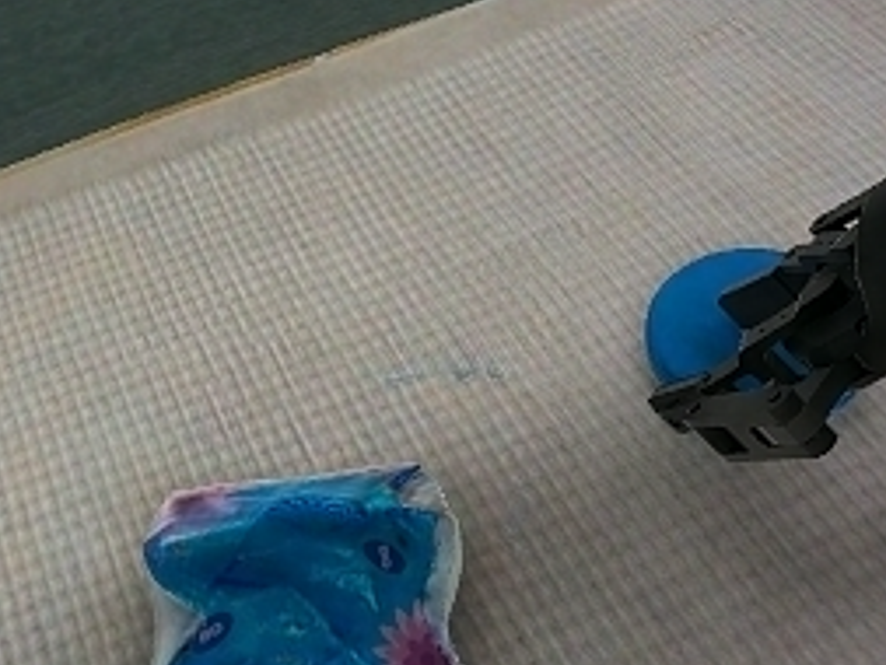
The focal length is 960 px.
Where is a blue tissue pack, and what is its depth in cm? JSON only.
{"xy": [225, 568], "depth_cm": 40.6}
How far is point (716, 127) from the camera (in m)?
0.551
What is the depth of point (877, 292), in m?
0.300
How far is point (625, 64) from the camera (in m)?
0.589
